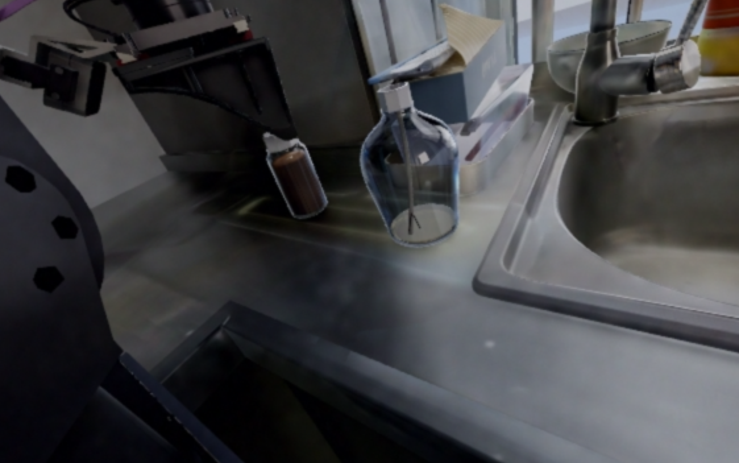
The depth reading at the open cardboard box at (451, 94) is 25 cm.
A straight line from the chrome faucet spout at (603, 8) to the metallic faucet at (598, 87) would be 7 cm long.
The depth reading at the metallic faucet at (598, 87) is 33 cm.
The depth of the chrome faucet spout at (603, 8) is 30 cm.
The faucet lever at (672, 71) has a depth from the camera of 27 cm.
